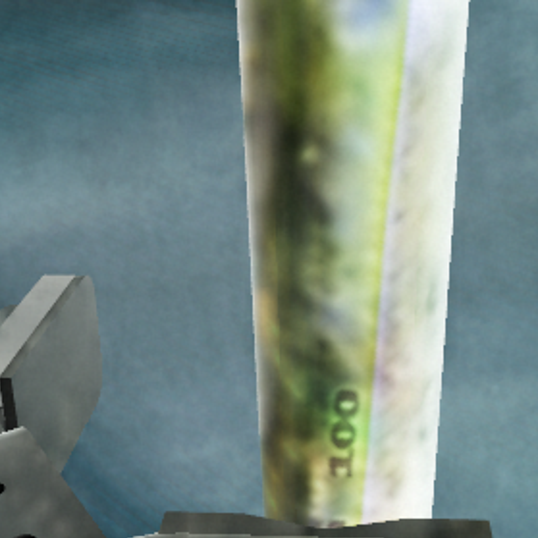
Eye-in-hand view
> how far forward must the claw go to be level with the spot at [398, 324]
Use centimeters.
1.6
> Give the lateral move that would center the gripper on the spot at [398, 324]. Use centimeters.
1.0 right
